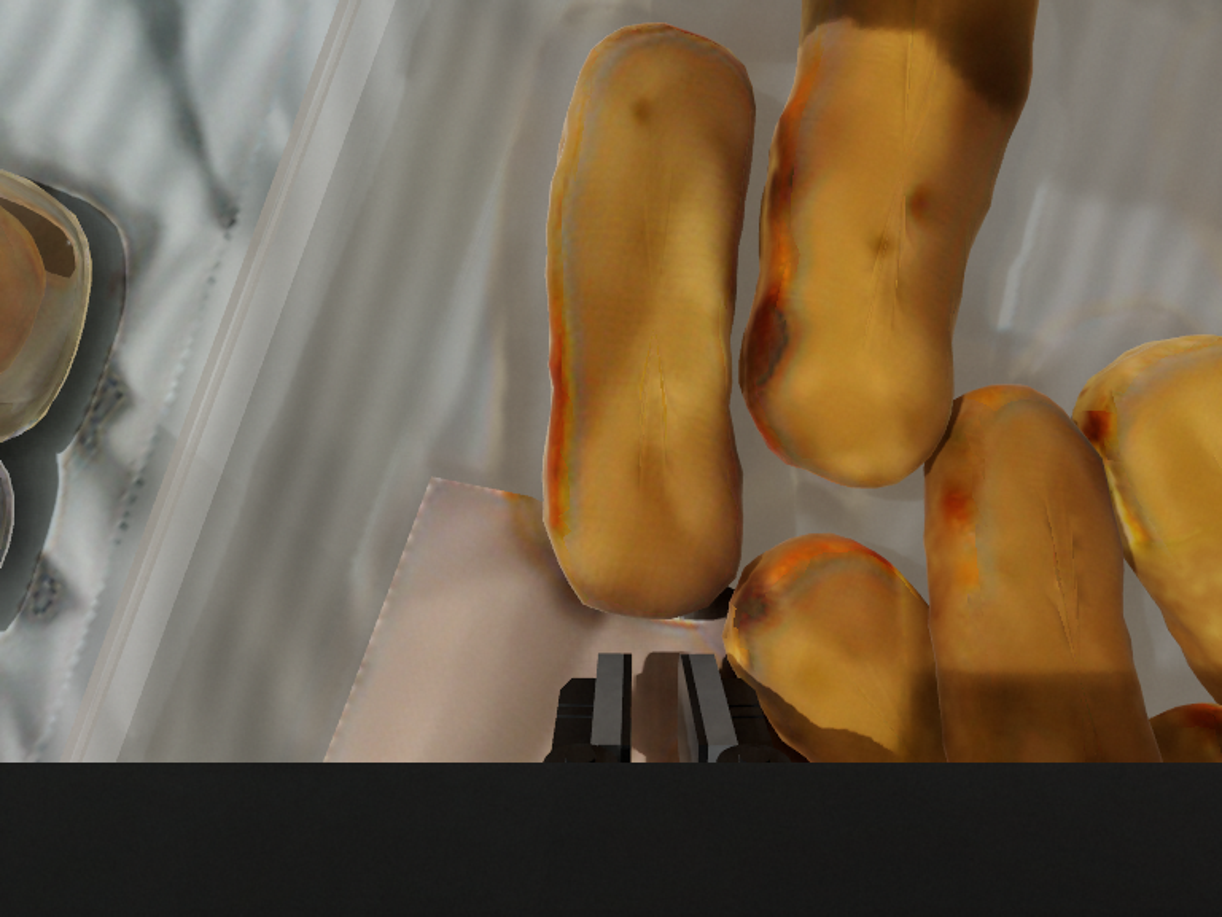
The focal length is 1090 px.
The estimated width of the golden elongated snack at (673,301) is 3.6 cm.
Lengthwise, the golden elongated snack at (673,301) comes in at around 11.4 cm.
